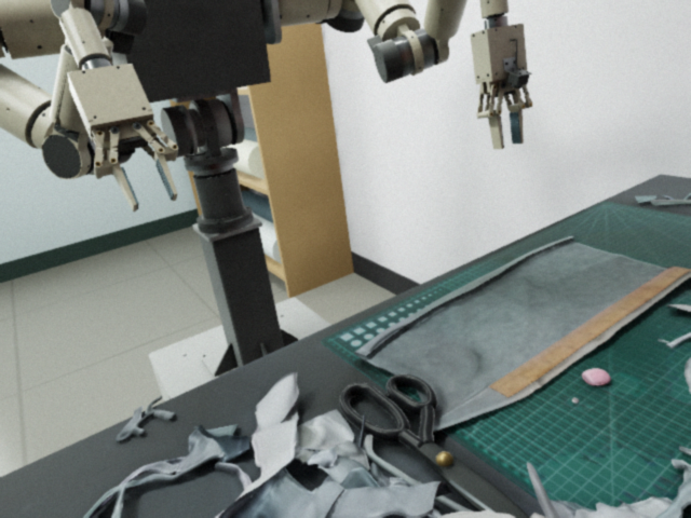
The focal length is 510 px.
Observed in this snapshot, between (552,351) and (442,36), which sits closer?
(552,351)

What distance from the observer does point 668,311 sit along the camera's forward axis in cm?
56.1

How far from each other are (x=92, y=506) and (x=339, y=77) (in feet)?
6.433

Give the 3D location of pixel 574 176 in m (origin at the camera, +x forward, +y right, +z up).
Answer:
(1.345, 0.609, 0.219)

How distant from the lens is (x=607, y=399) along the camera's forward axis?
0.449 m

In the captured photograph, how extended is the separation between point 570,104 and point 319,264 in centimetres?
139.0

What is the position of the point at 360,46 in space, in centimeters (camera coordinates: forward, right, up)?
(193.4, 5.6, 81.0)

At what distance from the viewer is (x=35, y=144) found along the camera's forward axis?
88.0 centimetres

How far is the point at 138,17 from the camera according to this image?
762mm

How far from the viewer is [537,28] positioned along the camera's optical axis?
1.300m

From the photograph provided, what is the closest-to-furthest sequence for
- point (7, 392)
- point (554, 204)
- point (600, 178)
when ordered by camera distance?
point (600, 178), point (554, 204), point (7, 392)

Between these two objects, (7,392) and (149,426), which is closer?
(149,426)

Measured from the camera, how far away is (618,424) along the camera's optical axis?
42.1 cm

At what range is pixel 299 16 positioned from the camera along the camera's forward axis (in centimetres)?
113.0

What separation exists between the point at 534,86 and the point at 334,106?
1047mm

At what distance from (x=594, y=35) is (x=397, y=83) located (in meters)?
0.755

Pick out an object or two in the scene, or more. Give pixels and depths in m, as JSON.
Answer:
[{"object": "grey strips", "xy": [685, 200], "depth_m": 0.840}, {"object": "small grey scrap", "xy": [133, 430], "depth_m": 0.488}, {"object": "black scissors", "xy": [461, 476], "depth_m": 0.379}]

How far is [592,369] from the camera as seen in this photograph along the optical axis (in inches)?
18.93
